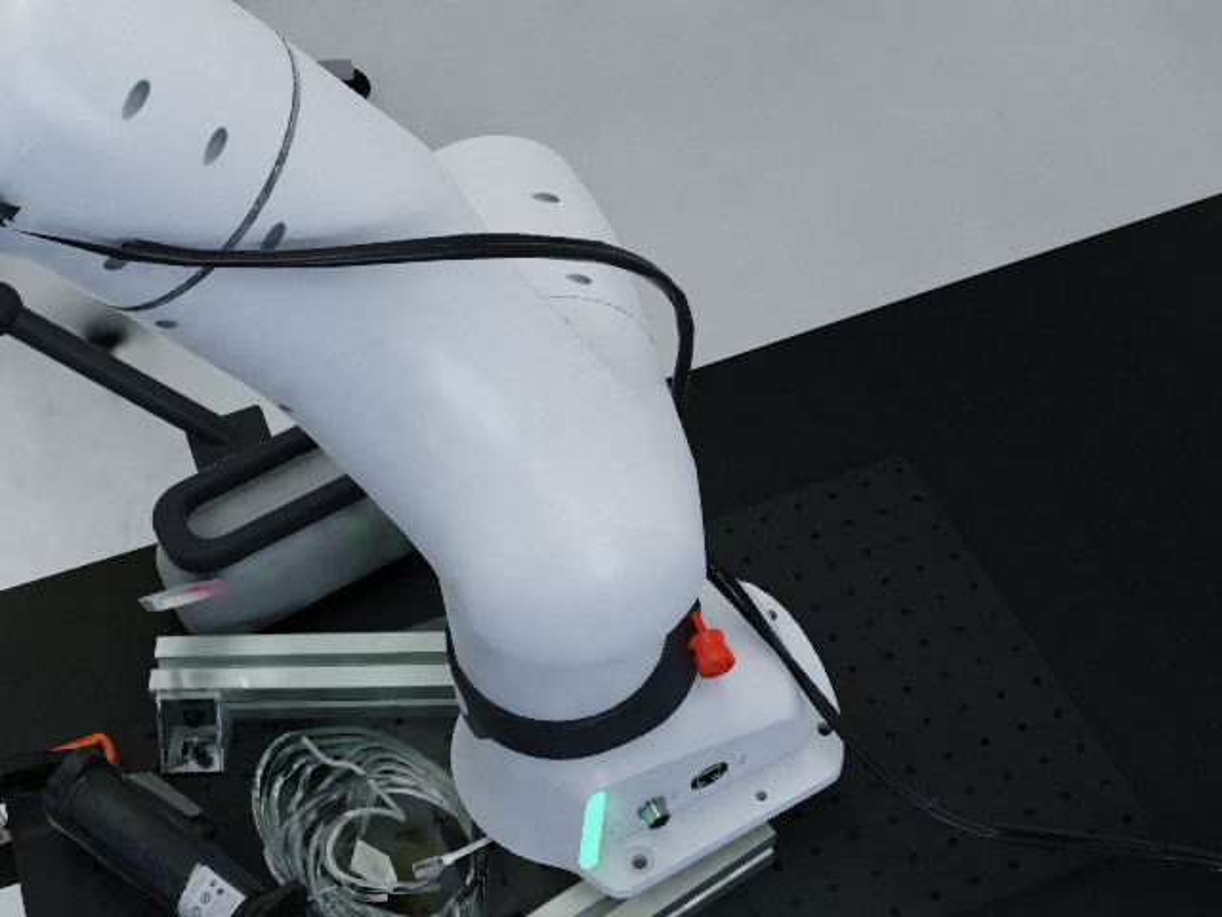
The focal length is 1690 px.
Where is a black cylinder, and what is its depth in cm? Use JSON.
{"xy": [178, 849], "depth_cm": 96.2}
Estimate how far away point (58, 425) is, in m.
2.18
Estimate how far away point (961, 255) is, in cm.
221.2
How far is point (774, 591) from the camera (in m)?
1.10
